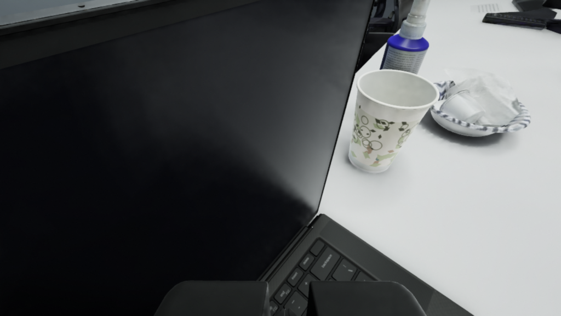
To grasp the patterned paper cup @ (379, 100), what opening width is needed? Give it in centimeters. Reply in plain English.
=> Edge to edge, the patterned paper cup @ (379, 100) spans 7.8 centimeters.
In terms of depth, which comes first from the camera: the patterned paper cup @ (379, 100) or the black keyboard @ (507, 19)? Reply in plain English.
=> Of the two, the patterned paper cup @ (379, 100) and the black keyboard @ (507, 19), the one nearest the camera is the patterned paper cup.
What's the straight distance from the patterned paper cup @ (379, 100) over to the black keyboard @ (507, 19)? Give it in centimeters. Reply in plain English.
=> The segment joining the patterned paper cup @ (379, 100) and the black keyboard @ (507, 19) has a length of 83.3 centimeters.
